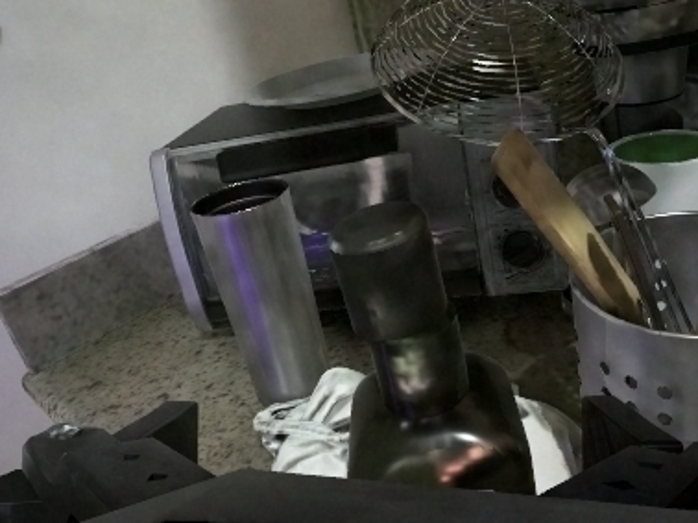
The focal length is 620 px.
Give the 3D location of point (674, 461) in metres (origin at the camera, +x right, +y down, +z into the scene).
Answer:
(0.039, 0.024, 0.072)

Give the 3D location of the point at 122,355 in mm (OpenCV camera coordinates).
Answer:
(-249, 103, 714)

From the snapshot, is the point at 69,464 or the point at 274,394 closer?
the point at 69,464

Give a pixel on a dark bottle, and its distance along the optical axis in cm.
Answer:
(477,444), 18.4 cm

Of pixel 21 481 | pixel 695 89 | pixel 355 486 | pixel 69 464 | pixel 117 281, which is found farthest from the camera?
pixel 117 281

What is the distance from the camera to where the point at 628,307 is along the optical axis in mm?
277

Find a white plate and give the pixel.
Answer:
(320, 84)

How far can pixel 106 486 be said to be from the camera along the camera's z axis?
66 mm

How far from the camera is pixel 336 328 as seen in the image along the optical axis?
0.659 m

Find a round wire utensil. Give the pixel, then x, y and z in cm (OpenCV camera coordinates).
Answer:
(601, 30), at (15.4, -14.1, 36.3)

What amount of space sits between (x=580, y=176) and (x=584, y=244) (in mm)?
101

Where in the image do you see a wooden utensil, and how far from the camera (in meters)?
[512,150], 0.251 meters

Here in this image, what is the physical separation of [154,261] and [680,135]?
602 millimetres

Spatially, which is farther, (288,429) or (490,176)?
(490,176)

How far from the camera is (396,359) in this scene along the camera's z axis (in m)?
0.183

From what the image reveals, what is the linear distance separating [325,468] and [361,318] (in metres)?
0.294

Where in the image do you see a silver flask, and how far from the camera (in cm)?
(276, 357), 52.7 cm

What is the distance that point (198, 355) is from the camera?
67.6cm

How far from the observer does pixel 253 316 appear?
51.0cm

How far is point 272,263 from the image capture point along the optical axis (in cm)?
49.3

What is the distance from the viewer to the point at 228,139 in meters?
0.612

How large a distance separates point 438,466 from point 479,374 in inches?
1.37
